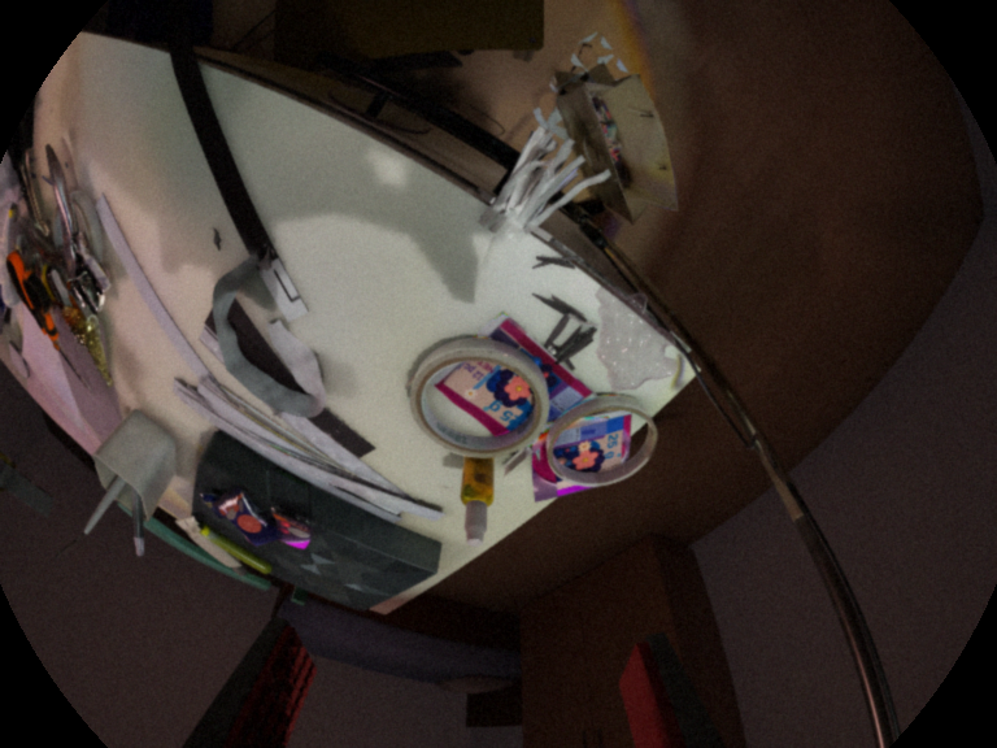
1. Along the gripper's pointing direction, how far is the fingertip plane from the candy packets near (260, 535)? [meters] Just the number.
0.172
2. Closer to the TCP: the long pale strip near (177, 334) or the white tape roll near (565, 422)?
white tape roll
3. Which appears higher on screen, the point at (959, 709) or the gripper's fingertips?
the gripper's fingertips
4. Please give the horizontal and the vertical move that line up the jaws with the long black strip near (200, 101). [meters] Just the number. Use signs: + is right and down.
(-0.175, -0.222)
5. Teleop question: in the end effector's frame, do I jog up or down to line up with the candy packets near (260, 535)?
down
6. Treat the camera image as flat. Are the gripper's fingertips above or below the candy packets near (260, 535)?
below
